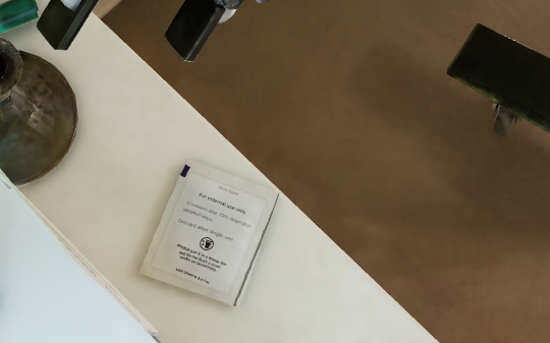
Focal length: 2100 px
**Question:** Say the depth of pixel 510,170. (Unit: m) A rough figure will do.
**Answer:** 2.5

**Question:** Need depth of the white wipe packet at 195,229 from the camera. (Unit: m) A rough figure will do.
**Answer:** 1.3

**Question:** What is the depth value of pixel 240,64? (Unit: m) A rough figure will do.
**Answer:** 2.5

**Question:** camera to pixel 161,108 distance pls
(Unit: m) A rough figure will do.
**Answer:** 1.4

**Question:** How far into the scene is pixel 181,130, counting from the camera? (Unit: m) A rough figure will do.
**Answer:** 1.4

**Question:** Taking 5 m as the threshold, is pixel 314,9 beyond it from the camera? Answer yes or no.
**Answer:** no

